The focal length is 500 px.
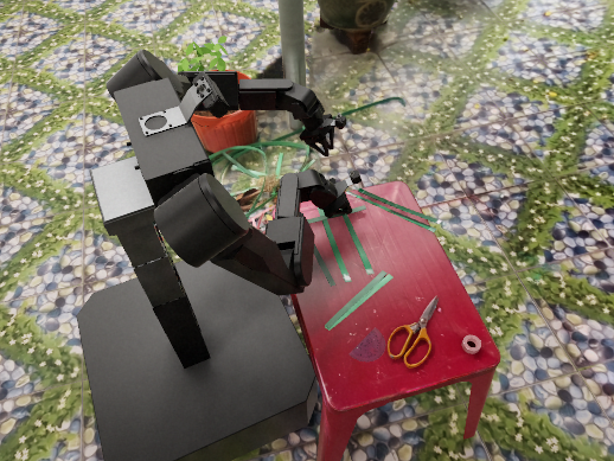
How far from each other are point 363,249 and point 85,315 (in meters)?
0.89

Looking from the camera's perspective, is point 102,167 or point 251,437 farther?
point 251,437

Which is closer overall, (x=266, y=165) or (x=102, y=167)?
(x=102, y=167)

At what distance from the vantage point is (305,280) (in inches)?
43.83

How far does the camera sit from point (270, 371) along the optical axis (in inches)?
56.29

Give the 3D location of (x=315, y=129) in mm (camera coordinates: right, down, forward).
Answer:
(25, -288, 1445)

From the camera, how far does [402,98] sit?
8.345 feet

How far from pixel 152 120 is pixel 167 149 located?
89 mm

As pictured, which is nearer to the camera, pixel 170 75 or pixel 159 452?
pixel 170 75

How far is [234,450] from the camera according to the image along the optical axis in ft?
4.67

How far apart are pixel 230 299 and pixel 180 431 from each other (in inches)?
16.45

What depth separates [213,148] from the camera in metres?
2.32

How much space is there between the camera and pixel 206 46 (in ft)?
7.25

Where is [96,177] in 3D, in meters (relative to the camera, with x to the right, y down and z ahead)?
(-0.412, -0.105, 0.978)

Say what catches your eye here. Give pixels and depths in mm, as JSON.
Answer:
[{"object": "purple half round protractor", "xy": [375, 339], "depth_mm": 1222}, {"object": "green strip", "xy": [362, 292], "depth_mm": 1305}, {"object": "orange handled scissors", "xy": [423, 335], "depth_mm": 1216}, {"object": "grey metal pipe", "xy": [294, 2], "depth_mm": 1950}]

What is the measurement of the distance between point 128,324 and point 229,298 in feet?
1.04

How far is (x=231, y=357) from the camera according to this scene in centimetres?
145.9

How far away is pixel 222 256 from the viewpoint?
881mm
